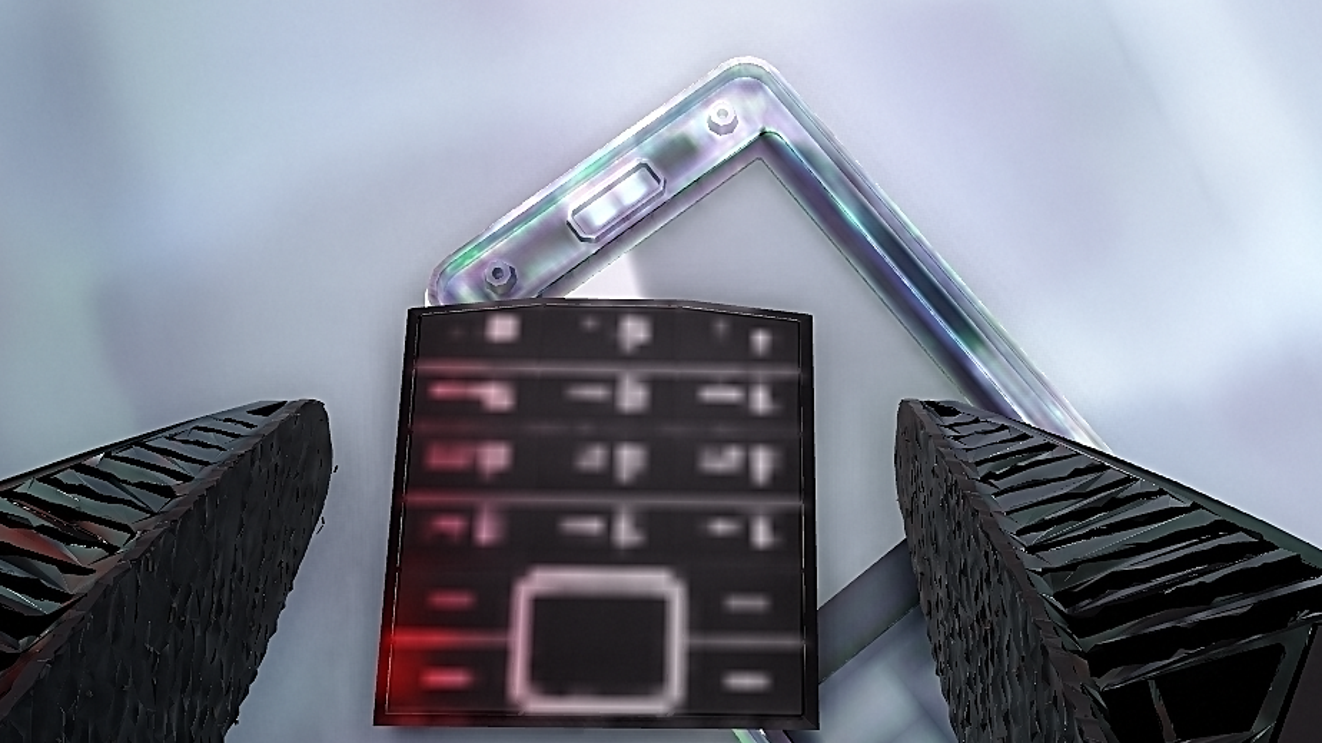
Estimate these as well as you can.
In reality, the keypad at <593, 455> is 4.9 centimeters wide.
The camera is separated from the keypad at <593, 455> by 14.3 centimeters.
